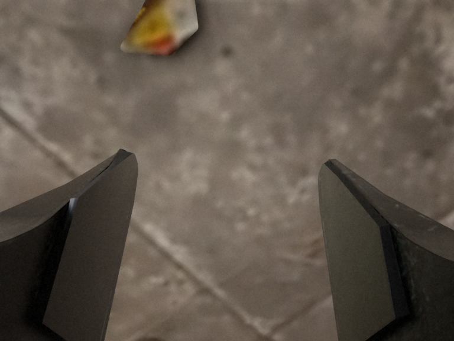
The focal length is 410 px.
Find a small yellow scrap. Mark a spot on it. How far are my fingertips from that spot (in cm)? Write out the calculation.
Where the fingertips would meet: at (226, 152), depth: about 14.3 cm
Small yellow scrap: at (159, 34), depth: about 17.9 cm
Forward = object depth - fingertip depth = 17.9 - 14.3 = 3.6 cm
Right of the fingertips: about -3.0 cm
Down from the fingertips: about -5.3 cm
Total distance = sqrt(forward^2 + right^2 + down^2) = sqrt(3.6^2 + (-3.0)^2 + (-5.3)^2) = 7.1 cm
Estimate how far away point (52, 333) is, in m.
0.09
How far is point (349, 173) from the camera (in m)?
0.13
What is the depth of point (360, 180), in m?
0.12
